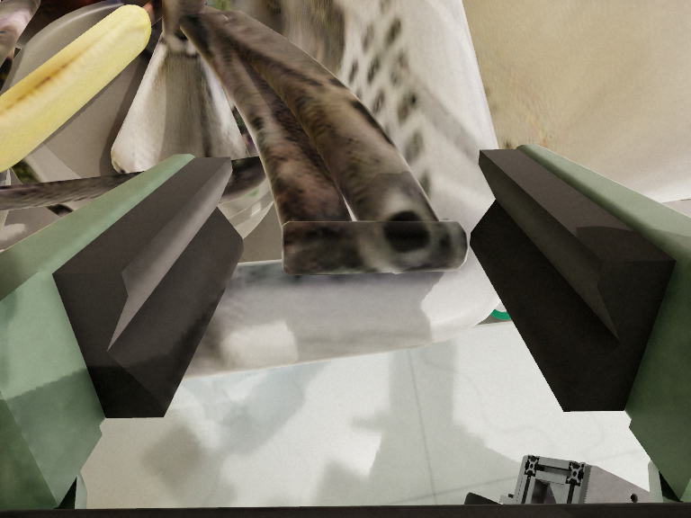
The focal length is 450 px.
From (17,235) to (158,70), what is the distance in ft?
0.407

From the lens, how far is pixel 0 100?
0.526 feet

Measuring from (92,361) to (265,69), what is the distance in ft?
0.423

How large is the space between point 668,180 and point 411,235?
194 millimetres

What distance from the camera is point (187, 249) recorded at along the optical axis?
78 mm

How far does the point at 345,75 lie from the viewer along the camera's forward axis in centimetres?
17.9

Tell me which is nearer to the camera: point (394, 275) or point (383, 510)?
point (383, 510)

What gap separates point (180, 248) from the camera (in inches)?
2.82

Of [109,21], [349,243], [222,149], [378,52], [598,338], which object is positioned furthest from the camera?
[222,149]

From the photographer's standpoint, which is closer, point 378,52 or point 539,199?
point 539,199

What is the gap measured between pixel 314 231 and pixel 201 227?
0.073 feet

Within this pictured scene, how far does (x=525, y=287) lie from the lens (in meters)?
0.072

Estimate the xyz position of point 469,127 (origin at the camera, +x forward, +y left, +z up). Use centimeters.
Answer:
(12.5, -3.5, 3.7)

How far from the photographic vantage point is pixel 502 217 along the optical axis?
3.49 inches

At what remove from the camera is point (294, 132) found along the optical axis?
0.139 m

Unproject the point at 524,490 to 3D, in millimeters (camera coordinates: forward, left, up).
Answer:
(609, -244, -317)

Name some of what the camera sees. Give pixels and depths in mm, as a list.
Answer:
- yellow handled utensil (114, 45): 187 mm

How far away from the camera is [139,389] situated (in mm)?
55
